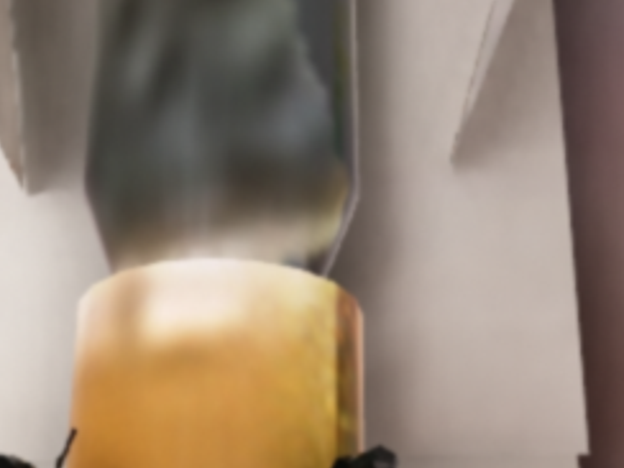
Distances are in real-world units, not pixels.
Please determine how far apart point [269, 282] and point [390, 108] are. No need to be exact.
3 centimeters.
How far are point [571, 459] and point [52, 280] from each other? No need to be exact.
4 centimeters.
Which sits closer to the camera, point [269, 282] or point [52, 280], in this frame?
Point [269, 282].
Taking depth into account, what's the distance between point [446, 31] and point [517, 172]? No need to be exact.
1 centimeter.
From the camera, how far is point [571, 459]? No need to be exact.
11 centimeters.
